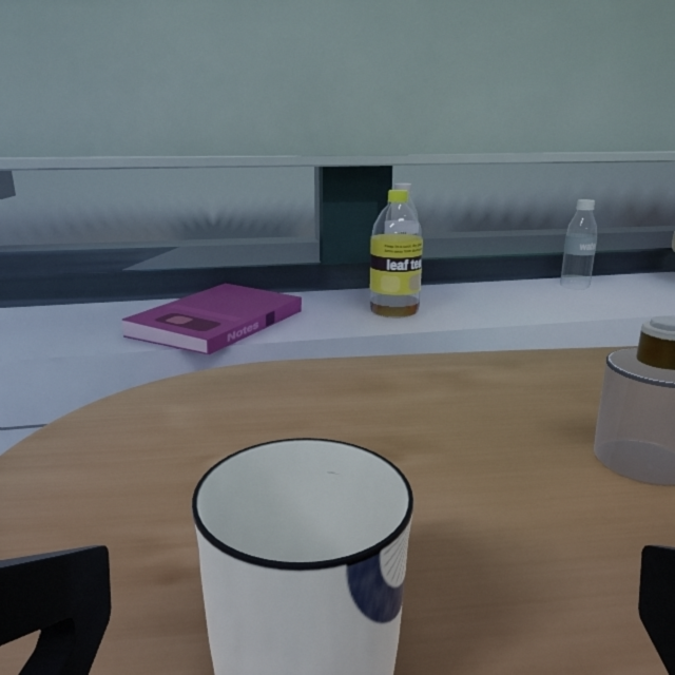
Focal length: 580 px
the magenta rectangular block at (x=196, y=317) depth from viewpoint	34.2 inches.
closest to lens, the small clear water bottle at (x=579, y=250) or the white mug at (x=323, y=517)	The white mug.
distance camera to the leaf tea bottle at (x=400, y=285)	36.7 inches.
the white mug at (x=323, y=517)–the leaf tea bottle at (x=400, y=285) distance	27.7 inches.
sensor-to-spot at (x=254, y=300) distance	38.0 inches.
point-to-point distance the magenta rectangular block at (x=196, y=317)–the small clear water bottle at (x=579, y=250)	28.8 inches.
